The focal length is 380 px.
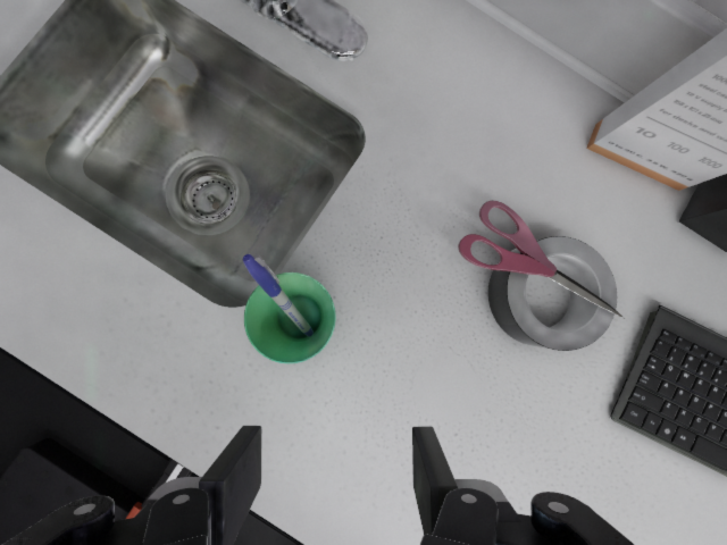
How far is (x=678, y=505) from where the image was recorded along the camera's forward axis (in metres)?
0.410

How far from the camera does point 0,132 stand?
1.446 feet

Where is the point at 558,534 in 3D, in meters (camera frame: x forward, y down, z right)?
(0.078, 0.054, 0.040)

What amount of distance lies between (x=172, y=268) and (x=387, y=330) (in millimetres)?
260

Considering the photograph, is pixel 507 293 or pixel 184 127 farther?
pixel 184 127

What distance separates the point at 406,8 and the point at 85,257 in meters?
0.459

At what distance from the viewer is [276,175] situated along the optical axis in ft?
1.869

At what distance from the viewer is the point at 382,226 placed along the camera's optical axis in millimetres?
421

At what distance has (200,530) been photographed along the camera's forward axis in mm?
79

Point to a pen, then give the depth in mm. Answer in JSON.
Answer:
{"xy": [291, 309], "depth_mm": 349}

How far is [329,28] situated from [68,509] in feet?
1.552

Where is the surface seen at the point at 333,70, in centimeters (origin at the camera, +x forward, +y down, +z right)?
(43.7, -23.4, -3.5)

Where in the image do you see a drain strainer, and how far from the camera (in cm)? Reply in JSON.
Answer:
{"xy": [205, 193], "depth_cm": 59.9}

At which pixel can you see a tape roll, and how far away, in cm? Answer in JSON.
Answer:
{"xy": [512, 291], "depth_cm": 37.3}

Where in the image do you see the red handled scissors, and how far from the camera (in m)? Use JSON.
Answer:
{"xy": [534, 262], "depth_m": 0.371}

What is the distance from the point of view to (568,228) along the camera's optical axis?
43.5 cm

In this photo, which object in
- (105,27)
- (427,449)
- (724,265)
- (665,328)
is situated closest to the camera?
(427,449)

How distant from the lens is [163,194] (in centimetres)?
56.9

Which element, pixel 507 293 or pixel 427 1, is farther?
pixel 427 1

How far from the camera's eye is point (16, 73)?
1.390 ft

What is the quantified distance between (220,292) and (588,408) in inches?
17.82
